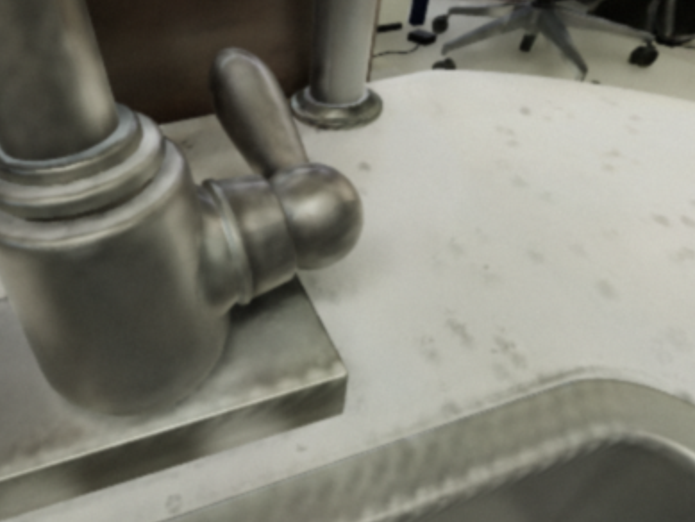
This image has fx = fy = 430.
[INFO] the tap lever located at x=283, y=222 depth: 8.8 centimetres
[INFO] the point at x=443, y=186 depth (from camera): 18.5 centimetres
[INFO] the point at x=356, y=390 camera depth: 12.2 centimetres
